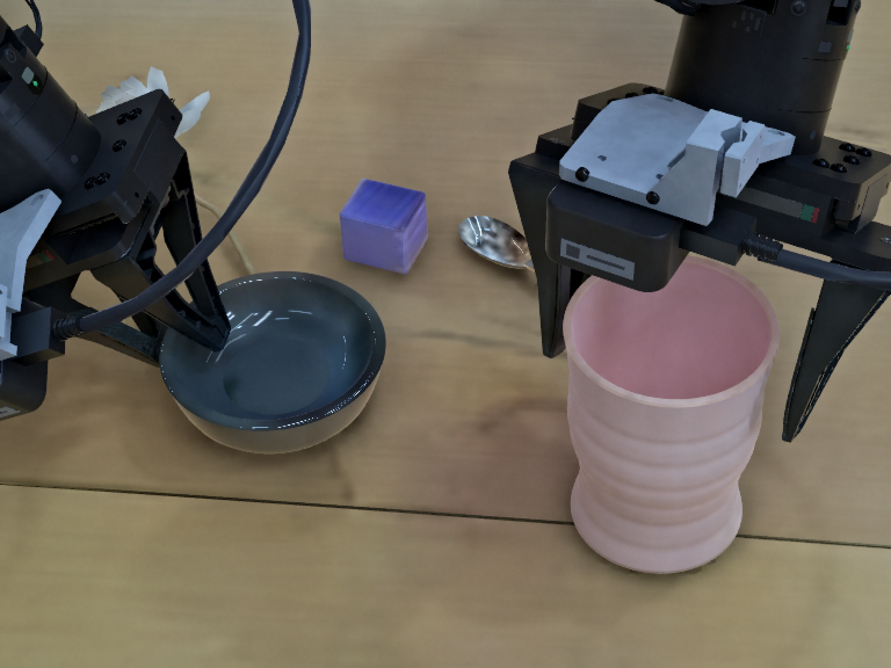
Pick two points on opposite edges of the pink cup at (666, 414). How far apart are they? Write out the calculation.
Actual size ≈ 7.0 cm
Opposite edges: (568, 419), (762, 410)
Size in pixels = √((762 − 568)² + (419 − 410)²) = 194 px
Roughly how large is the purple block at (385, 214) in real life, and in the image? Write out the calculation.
Actual size ≈ 3.7 cm
Opposite edges: (373, 266), (393, 185)
Size in pixels = √((393 − 373)² + (266 − 185)²) = 83 px
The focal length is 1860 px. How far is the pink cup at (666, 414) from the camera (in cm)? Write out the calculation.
Distance from the camera = focal length × actual size ÷ size in pixels = 1860 × 7.0 ÷ 194 = 67.1 cm
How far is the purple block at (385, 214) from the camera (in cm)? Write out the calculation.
Distance from the camera = focal length × actual size ÷ size in pixels = 1860 × 3.7 ÷ 83 = 82.9 cm
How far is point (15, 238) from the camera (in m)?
0.673
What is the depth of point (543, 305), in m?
0.682
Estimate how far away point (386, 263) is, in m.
0.837
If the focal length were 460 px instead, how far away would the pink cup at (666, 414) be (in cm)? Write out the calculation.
Distance from the camera = focal length × actual size ÷ size in pixels = 460 × 7.0 ÷ 194 = 16.6 cm
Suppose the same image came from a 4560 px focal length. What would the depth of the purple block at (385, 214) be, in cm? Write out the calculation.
Distance from the camera = focal length × actual size ÷ size in pixels = 4560 × 3.7 ÷ 83 = 203.3 cm
